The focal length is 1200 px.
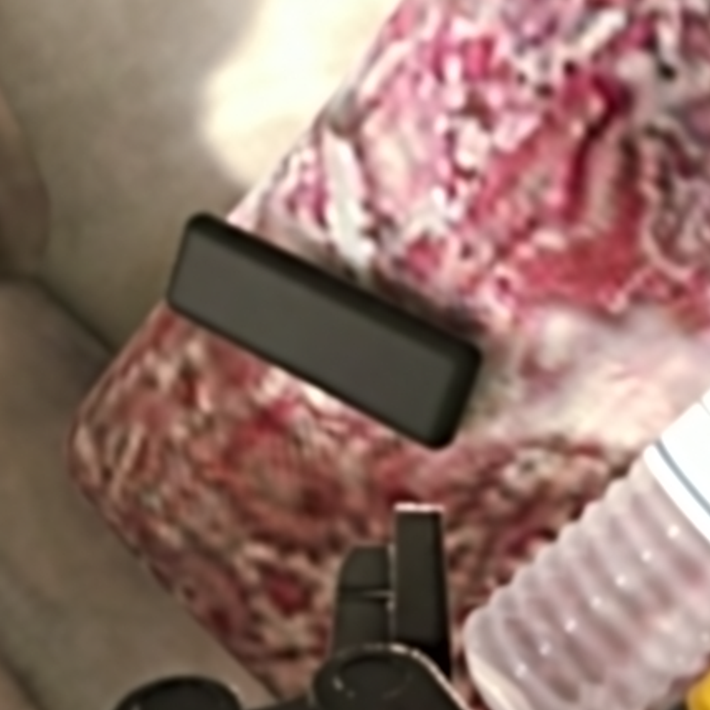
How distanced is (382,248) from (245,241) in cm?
4.8

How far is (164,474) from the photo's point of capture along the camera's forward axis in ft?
1.56

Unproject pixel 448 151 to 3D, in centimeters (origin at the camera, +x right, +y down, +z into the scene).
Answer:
(3.0, -6.7, 38.6)

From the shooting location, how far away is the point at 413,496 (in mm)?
429

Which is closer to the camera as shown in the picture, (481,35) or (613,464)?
(481,35)

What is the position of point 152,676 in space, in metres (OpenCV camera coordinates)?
(-0.084, 0.133, 0.521)

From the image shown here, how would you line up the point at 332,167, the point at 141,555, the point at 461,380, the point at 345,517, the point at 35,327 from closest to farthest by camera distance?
the point at 461,380 < the point at 332,167 < the point at 345,517 < the point at 141,555 < the point at 35,327

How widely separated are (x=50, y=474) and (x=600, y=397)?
27.1cm

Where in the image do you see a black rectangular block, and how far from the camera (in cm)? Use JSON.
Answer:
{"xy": [298, 294], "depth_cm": 40.8}

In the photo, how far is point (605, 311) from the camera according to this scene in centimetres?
39.8

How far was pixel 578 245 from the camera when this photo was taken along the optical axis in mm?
381

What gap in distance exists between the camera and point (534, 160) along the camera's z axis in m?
0.37

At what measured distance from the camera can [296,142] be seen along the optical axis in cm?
43.4

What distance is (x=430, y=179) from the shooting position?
39.2 centimetres

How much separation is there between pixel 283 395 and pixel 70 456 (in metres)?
0.10

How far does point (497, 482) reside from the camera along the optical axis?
1.393ft

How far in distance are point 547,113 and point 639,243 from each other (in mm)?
55

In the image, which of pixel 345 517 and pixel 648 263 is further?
pixel 345 517
